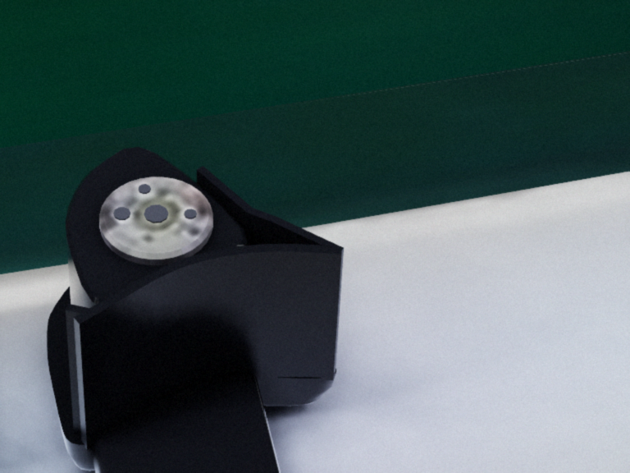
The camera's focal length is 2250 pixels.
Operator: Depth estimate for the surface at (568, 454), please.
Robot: 552 millimeters
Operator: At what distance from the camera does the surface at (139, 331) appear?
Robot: 514 millimeters
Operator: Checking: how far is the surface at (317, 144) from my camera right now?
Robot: 628 millimeters
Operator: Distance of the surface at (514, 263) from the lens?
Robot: 595 millimeters
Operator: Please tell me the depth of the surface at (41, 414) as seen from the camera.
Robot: 555 millimeters
